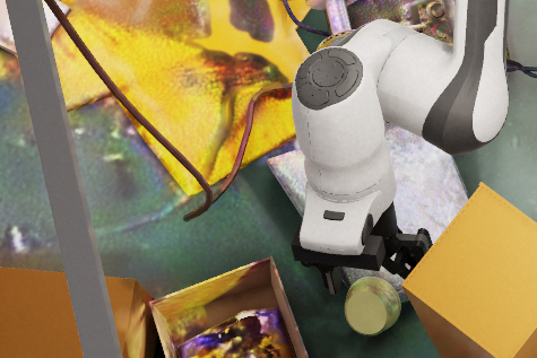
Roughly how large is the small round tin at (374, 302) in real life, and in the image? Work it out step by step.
Actual span ≈ 6.4 cm
Endpoints: (347, 321), (395, 289)
Apparent span = sqrt((395 - 347)^2 + (321 - 289)^2) = 58 px
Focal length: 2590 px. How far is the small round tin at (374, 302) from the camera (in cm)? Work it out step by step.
Depth = focal length * actual span / apparent span = 2590 * 6.4 / 58 = 285.8 cm
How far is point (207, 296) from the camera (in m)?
2.810
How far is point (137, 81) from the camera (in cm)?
292.9
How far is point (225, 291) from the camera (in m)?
2.813
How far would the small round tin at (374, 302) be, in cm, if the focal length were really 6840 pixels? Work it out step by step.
Depth = focal length * actual span / apparent span = 6840 * 6.4 / 58 = 754.8 cm
